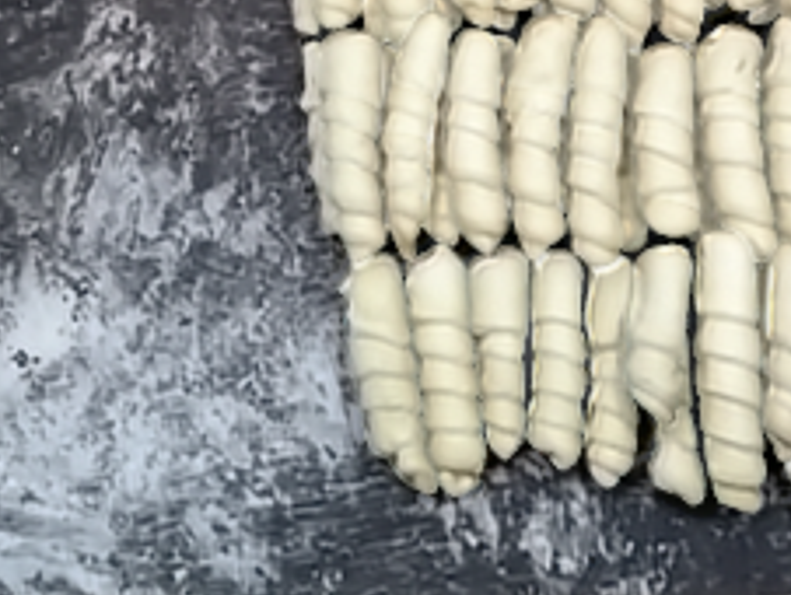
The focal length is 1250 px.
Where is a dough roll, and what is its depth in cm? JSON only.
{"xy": [663, 341], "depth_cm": 47.1}
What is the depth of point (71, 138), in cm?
57.8
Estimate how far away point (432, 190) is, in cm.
52.3
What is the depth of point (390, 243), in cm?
53.6
